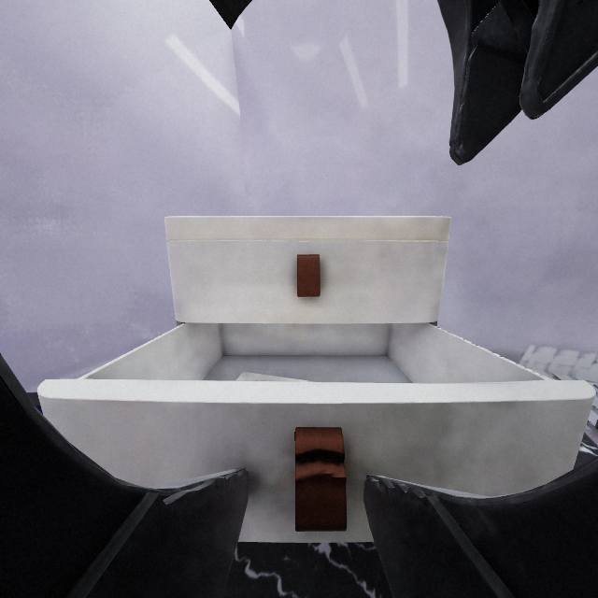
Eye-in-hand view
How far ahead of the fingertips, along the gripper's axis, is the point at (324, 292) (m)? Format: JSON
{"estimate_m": 0.100}
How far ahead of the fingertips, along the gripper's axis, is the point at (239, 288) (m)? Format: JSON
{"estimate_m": 0.100}
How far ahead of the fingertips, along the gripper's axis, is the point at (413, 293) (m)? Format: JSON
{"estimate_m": 0.102}
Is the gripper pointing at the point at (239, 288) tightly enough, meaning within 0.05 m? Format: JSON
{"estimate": false}
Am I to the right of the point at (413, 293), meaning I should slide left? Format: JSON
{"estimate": false}
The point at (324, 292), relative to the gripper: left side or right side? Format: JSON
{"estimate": "right"}
